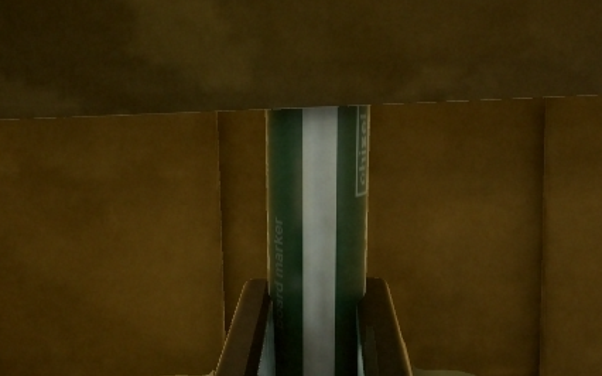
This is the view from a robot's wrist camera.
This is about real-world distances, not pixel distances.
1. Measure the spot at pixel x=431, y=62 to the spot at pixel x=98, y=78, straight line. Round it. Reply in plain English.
Measured in 3D, the distance from the spot at pixel x=431, y=62 to the spot at pixel x=98, y=78 is 4 centimetres.
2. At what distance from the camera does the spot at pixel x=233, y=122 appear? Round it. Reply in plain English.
The range from the camera to the spot at pixel x=233, y=122 is 18 centimetres.
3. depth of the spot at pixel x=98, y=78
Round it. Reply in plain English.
The spot at pixel x=98, y=78 appears at a camera distance of 7 centimetres.
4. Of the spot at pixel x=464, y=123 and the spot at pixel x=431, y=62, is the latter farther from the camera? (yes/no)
No.
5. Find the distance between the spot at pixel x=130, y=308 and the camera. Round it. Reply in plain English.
The spot at pixel x=130, y=308 lies at roughly 18 centimetres from the camera.
